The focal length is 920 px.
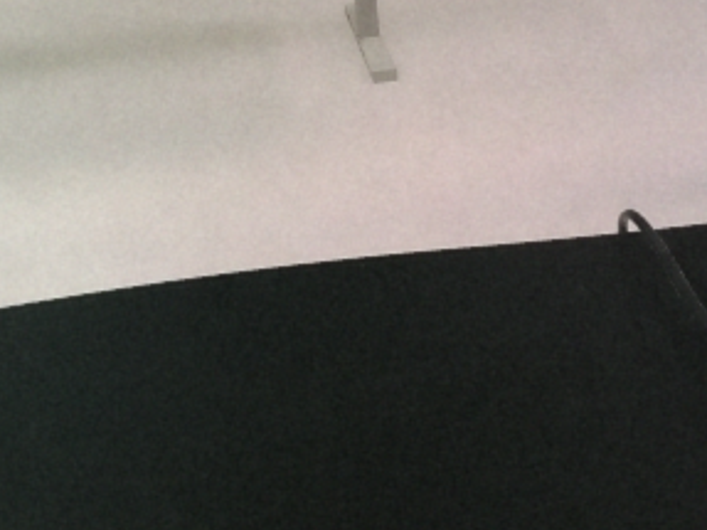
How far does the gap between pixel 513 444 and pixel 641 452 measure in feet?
0.182

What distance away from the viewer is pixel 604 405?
16.23 inches

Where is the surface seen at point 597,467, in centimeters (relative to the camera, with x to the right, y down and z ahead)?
(10.4, 8.6, 38.2)

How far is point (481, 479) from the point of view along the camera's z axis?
0.385 m

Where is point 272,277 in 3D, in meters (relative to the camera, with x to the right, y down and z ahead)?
(-0.044, 0.007, 0.534)

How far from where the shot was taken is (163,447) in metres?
0.426

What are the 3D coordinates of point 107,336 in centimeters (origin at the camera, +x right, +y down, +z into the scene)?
(-12.5, 3.7, 50.3)

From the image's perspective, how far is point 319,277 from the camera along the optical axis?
1.734ft

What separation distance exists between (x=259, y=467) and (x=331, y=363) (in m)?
0.072

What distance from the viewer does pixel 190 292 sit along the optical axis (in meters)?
0.530

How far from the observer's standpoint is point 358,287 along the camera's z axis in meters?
0.516

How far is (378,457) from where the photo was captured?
40.4 cm

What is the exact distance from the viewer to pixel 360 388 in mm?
443

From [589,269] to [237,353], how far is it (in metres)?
0.196

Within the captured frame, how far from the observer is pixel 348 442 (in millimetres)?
414
